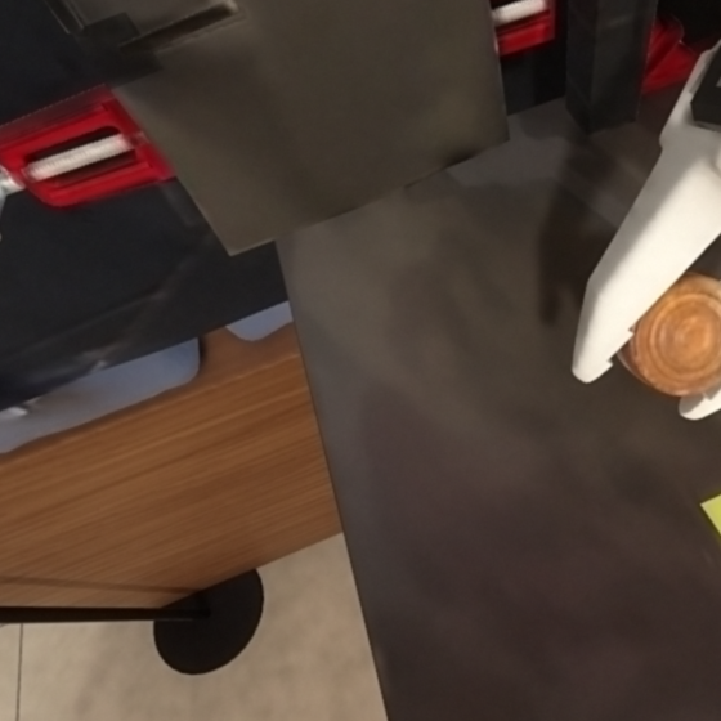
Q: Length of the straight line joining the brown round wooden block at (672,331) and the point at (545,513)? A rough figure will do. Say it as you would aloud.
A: Seven centimetres
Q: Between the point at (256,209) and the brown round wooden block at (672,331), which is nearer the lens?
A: The brown round wooden block at (672,331)
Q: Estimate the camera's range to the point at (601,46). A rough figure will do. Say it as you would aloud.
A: Eighteen centimetres
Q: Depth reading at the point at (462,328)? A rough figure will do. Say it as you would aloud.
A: Nineteen centimetres
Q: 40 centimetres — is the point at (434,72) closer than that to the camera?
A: Yes
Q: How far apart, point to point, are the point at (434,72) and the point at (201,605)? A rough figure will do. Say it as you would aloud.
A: Ninety-five centimetres
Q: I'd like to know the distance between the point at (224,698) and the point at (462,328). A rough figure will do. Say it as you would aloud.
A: Ninety-one centimetres
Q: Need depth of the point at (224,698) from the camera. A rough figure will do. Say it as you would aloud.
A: Ninety centimetres
